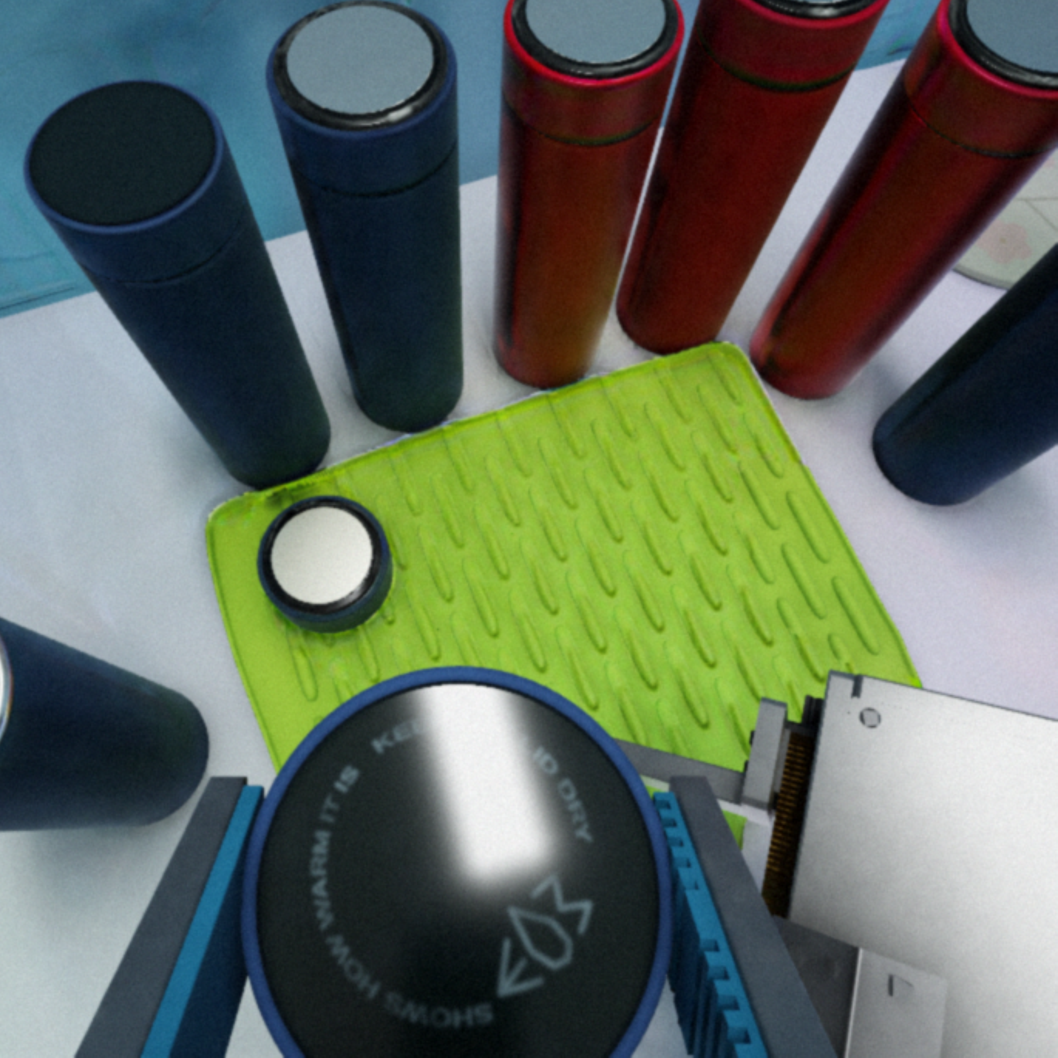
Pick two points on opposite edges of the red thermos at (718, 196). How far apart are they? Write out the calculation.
Physical size ≈ 6.1 cm
Endpoints: (650, 177), (779, 214)
Size in pixels = √((779 - 650)² + (214 - 177)²) = 134 px
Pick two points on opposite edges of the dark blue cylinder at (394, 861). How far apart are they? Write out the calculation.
Physical size ≈ 6.2 cm
Endpoints: (245, 861), (668, 861)
Size in pixels = 668 - 245 = 423 px
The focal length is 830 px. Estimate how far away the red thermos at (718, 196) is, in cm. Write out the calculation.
Distance = focal length · physical size / size in pixels = 830 · 6.1 / 134 = 37.8 cm
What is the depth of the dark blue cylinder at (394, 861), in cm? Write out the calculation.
Distance = focal length · physical size / size in pixels = 830 · 6.2 / 423 = 12.2 cm
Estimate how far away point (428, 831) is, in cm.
12.3
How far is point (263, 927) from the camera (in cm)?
11.8
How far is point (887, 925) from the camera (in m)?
0.18
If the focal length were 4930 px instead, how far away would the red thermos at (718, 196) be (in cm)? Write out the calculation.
Distance = focal length · physical size / size in pixels = 4930 · 6.1 / 134 = 224.4 cm
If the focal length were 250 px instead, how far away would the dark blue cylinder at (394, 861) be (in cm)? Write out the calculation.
Distance = focal length · physical size / size in pixels = 250 · 6.2 / 423 = 3.7 cm
